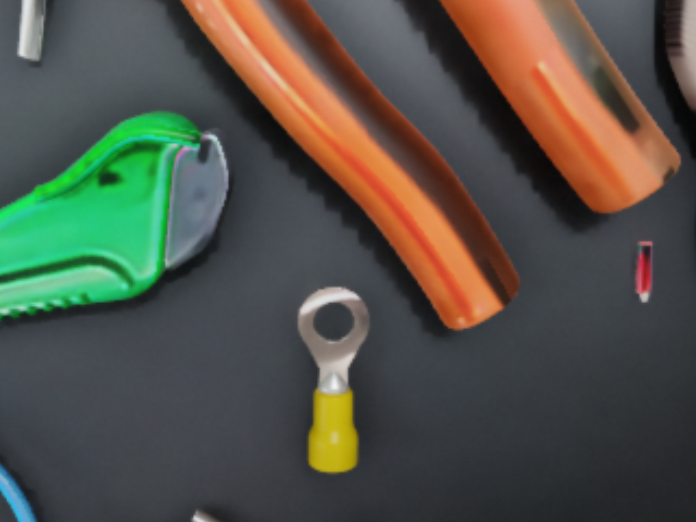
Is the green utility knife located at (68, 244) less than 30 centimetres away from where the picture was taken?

Yes

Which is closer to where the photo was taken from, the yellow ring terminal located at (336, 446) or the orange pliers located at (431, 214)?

orange pliers

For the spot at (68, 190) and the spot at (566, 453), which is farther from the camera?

spot at (566, 453)

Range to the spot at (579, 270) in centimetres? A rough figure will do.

16

